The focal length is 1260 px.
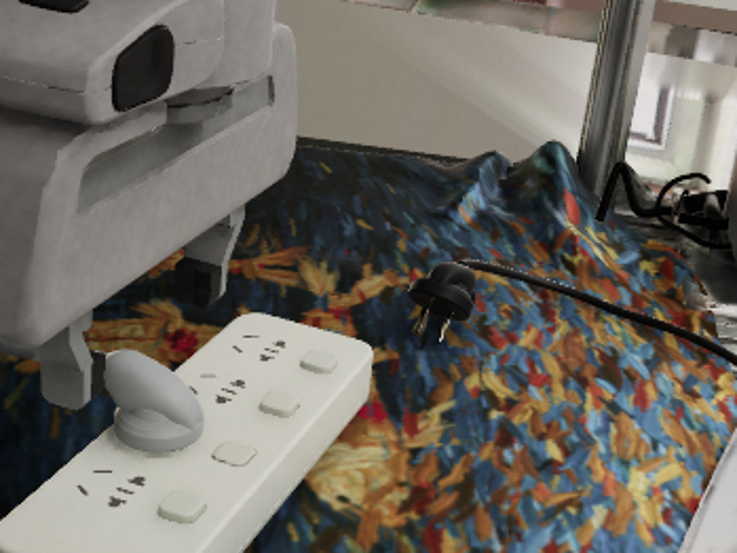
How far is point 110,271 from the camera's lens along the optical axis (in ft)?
1.457

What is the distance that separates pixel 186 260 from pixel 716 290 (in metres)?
0.357

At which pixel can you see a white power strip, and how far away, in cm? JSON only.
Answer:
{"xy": [102, 537], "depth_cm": 47.0}

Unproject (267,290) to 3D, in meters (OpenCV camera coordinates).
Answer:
(-0.057, 0.008, 0.720)

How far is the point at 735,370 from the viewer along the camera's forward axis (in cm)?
68.9

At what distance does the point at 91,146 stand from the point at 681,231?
0.516 m

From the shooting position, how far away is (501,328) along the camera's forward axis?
0.705 metres

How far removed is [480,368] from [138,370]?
0.684 ft

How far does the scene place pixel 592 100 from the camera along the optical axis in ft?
2.789

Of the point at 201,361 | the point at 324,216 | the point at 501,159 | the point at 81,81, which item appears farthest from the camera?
the point at 501,159

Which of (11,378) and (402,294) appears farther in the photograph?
(402,294)

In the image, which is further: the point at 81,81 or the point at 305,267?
the point at 305,267

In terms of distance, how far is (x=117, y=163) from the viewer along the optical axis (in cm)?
43.6

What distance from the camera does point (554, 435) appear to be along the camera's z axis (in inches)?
24.04

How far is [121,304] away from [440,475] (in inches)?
8.46

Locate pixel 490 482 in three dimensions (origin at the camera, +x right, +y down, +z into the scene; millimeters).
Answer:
(55, 93, 571)

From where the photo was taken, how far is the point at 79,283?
0.427 meters

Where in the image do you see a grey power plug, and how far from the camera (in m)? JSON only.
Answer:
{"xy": [161, 397], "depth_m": 0.517}

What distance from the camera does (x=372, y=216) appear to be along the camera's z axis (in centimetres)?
83.0
